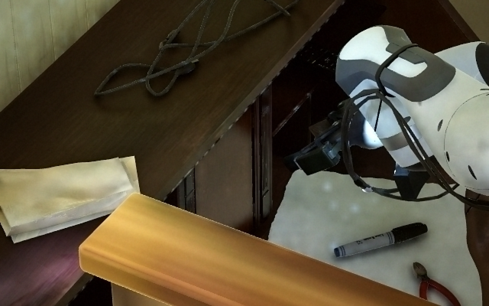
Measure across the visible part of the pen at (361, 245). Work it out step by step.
True size ≈ 8.8 cm
Endpoints: (334, 253), (394, 236)
Size in pixels = √((394 - 334)² + (253 - 236)²) = 62 px
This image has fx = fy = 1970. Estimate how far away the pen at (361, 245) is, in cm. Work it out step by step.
Depth = focal length · true size / size in pixels = 1970 · 8.8 / 62 = 279.6 cm
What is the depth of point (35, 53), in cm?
264.4
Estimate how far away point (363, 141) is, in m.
2.513
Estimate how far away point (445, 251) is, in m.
2.717
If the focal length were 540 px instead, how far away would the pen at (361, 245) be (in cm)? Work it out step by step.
Depth = focal length · true size / size in pixels = 540 · 8.8 / 62 = 76.6 cm
